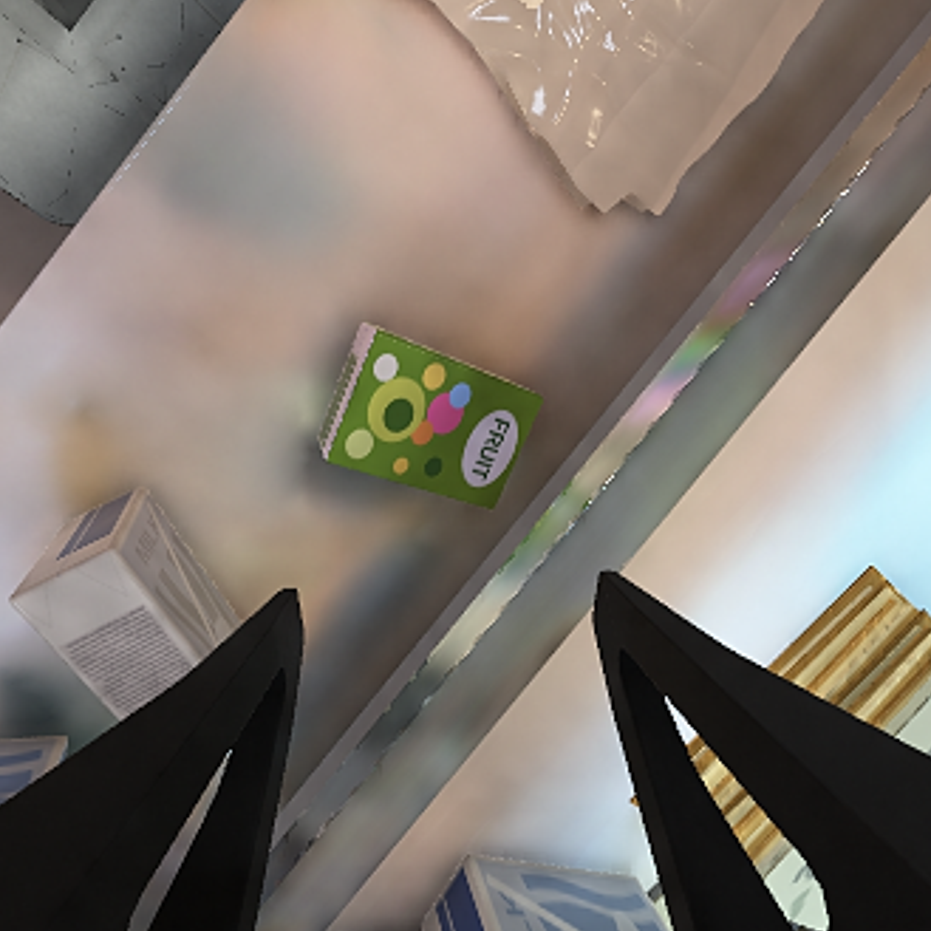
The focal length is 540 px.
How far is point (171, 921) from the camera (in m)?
0.077
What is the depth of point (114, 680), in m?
0.212
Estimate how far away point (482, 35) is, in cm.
23.9
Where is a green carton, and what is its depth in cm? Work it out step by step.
Location: (434, 394)
Edge pixels: (337, 388), (517, 460)
Size in pixels = √((517 − 337)² + (460 − 388)²) = 194 px
Physical size ≈ 9.5 cm
Distance = focal length × physical size / size in pixels = 540 × 9.5 / 194 = 26.4 cm
